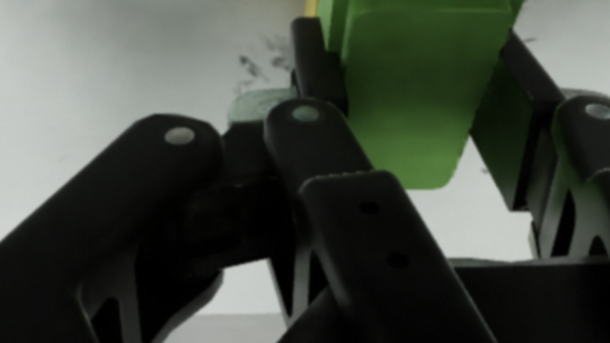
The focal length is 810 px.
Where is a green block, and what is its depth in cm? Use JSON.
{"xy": [396, 18], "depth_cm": 13.0}
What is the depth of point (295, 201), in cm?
10.2
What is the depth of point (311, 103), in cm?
12.1
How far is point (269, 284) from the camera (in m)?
0.338
